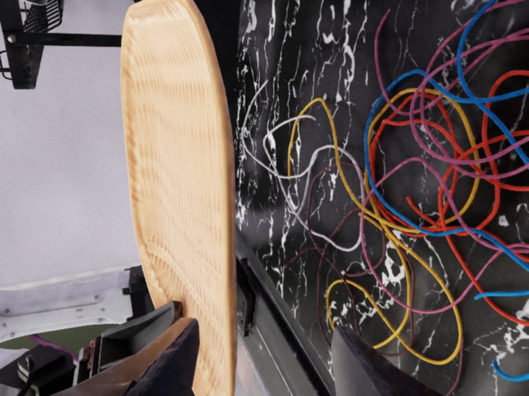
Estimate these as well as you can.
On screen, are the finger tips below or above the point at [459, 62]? Below
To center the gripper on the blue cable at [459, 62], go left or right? Right
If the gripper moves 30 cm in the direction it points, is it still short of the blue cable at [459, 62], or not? No
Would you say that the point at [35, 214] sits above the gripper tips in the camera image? Yes
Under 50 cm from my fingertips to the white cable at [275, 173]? Yes
